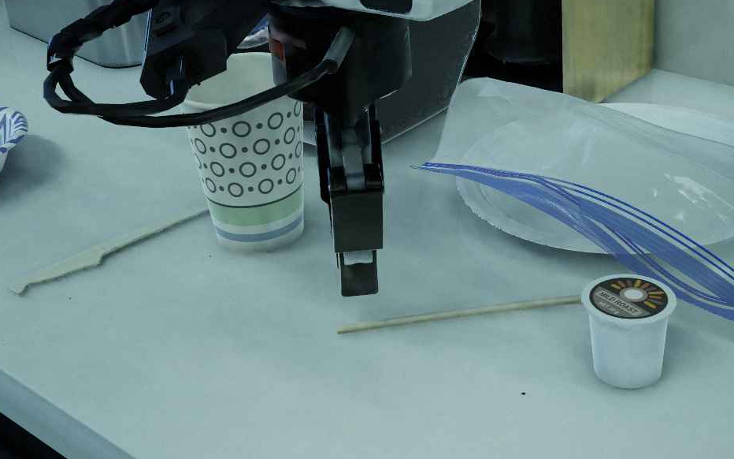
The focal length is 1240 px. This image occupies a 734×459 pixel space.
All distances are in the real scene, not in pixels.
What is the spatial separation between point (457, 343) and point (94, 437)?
21.3cm

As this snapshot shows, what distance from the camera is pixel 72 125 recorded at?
3.476 ft

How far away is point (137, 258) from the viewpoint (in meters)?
0.848

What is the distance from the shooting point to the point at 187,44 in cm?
57.4

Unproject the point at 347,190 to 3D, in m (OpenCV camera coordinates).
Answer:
(-0.010, -0.020, 0.630)

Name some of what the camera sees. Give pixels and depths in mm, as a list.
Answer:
- clear zip bag [639,173]: 703 mm
- coffee pod [622,330]: 652 mm
- knife [132,236]: 866 mm
- wooden stir stick [566,300]: 749 mm

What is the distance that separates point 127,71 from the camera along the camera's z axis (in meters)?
1.159

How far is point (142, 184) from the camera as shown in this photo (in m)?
0.946

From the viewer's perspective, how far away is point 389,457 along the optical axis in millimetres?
642

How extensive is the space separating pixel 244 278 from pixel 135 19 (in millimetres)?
425

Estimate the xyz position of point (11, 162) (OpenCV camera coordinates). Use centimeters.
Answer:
(-28.7, -5.4, 100.3)

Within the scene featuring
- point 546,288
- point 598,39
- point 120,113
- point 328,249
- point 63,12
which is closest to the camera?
point 120,113

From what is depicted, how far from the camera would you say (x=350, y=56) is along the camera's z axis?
0.623 m

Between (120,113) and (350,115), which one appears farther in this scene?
(350,115)

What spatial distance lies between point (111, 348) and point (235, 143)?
15.0 cm

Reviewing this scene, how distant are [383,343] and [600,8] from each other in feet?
1.229

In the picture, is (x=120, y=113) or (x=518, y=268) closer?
(x=120, y=113)

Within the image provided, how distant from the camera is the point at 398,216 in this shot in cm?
86.7
